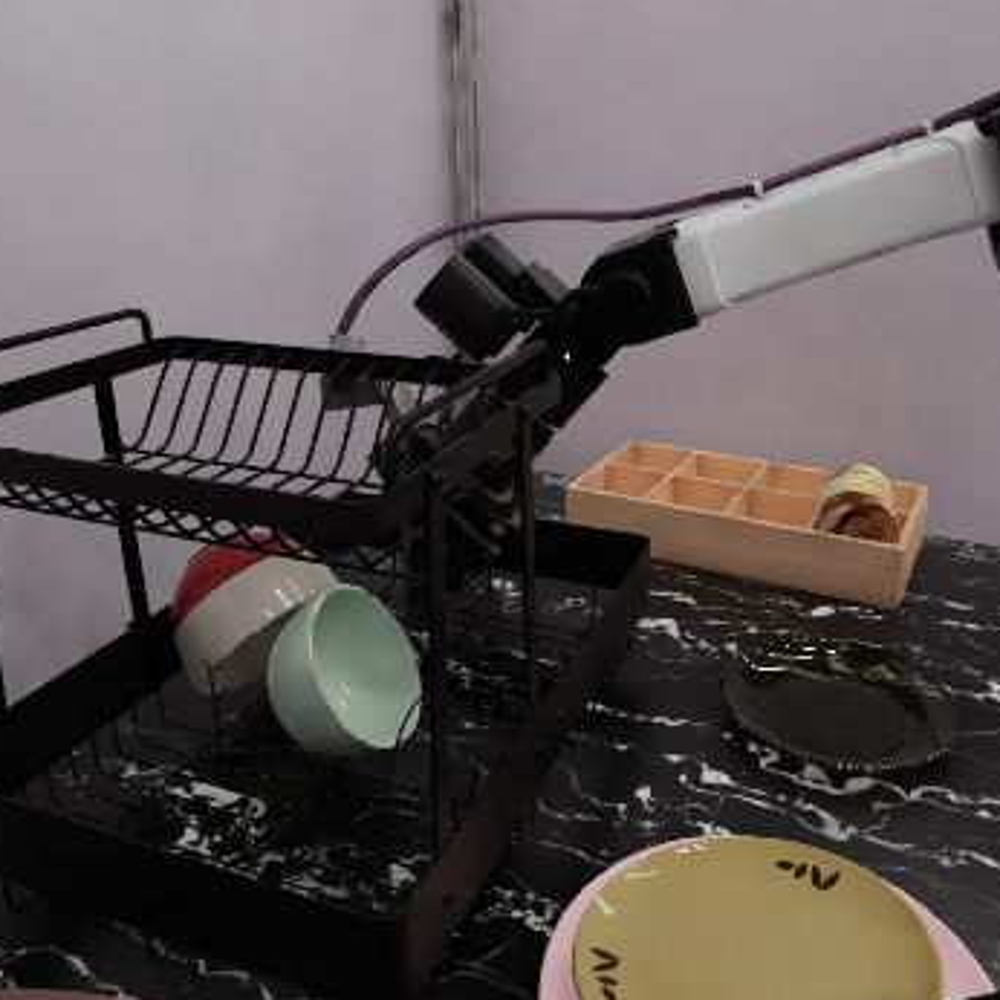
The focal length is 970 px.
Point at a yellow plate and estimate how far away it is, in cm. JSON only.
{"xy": [721, 946], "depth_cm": 43.4}
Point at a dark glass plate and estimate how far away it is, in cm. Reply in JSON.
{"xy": [816, 718], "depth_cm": 66.1}
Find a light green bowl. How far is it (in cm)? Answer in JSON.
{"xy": [356, 700], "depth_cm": 64.1}
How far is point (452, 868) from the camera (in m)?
0.43
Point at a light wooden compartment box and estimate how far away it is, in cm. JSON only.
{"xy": [778, 530], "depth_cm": 84.0}
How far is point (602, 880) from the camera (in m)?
0.49
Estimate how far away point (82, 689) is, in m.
0.57
